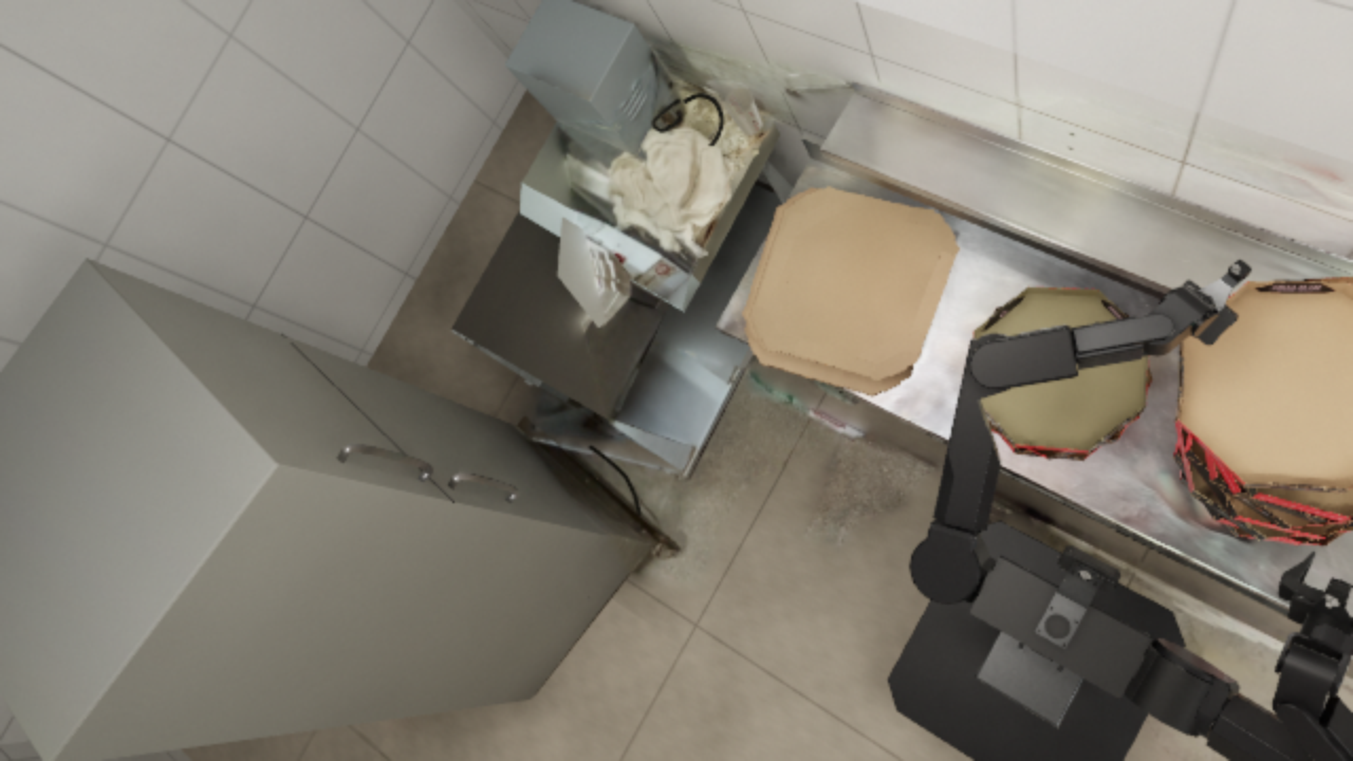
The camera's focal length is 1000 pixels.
1. ok so the flat cardboard sheet near (821, 303) and the beige cloth, which one is further away from the camera in this shot
Between the beige cloth and the flat cardboard sheet near (821, 303), the one that lies farther from the camera is the beige cloth.
2. Grasp planning: width of the flat cardboard sheet near (821, 303)?
The true width of the flat cardboard sheet near (821, 303) is 0.42 meters.
